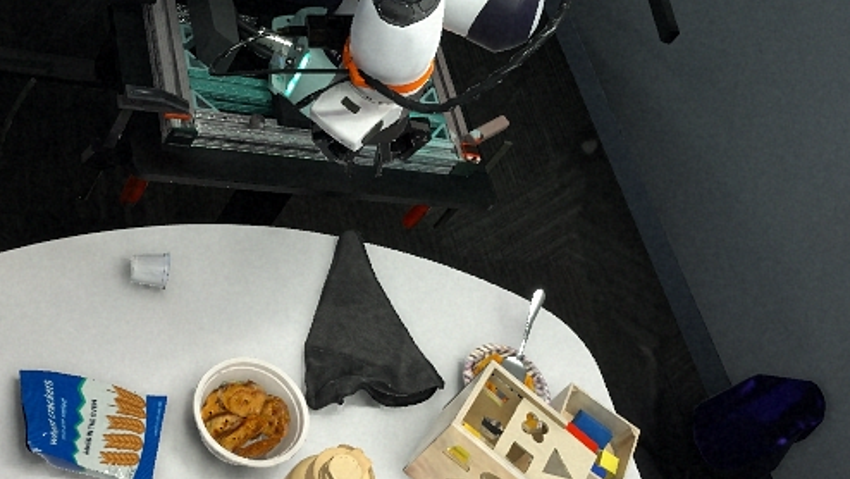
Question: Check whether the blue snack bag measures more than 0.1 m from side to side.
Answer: yes

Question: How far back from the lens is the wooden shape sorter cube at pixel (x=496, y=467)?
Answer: 1.63 m

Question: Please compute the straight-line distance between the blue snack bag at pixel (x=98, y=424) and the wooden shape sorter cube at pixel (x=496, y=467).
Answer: 0.50 m

